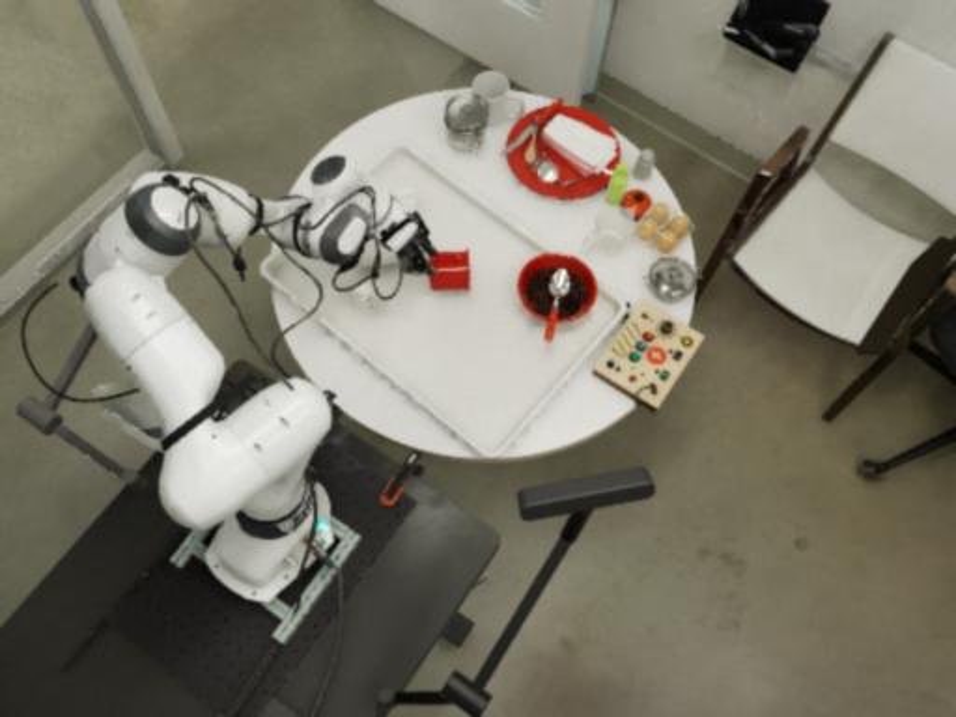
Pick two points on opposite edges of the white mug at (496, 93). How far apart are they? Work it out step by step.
Actual span ≈ 11.5 cm
Endpoints: (485, 71), (508, 117)
Apparent span = √((508 − 485)² + (117 − 71)²) = 51 px
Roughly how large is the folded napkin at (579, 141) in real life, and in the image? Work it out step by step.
Actual span ≈ 16.5 cm
Endpoints: (551, 119), (608, 164)
Apparent span = √((608 − 551)² + (164 − 119)²) = 73 px
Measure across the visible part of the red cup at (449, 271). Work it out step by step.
Actual span ≈ 7.7 cm
Endpoints: (449, 252), (449, 290)
Apparent span = 290 − 252 = 38 px
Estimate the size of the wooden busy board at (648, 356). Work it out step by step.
Actual span ≈ 15.0 cm
Endpoints: (616, 335), (679, 376)
Apparent span = √((679 − 616)² + (376 − 335)²) = 75 px
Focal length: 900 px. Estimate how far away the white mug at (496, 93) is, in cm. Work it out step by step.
Depth = focal length × actual span / apparent span = 900 × 11.5 / 51 = 202.9 cm
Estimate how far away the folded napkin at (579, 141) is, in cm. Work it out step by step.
Depth = focal length × actual span / apparent span = 900 × 16.5 / 73 = 203.4 cm
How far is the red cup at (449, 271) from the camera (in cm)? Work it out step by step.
Depth = focal length × actual span / apparent span = 900 × 7.7 / 38 = 182.4 cm
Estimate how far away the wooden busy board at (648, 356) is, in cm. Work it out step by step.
Depth = focal length × actual span / apparent span = 900 × 15.0 / 75 = 180.0 cm
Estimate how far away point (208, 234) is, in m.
1.356
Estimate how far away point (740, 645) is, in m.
2.333
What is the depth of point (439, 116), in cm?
208.6
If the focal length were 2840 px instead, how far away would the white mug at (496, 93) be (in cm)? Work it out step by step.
Depth = focal length × actual span / apparent span = 2840 × 11.5 / 51 = 640.4 cm
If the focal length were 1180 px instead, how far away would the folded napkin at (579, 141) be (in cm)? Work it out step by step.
Depth = focal length × actual span / apparent span = 1180 × 16.5 / 73 = 266.7 cm
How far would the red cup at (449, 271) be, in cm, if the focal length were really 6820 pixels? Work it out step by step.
Depth = focal length × actual span / apparent span = 6820 × 7.7 / 38 = 1381.9 cm
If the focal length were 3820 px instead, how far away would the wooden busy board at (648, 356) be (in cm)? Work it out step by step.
Depth = focal length × actual span / apparent span = 3820 × 15.0 / 75 = 764.0 cm
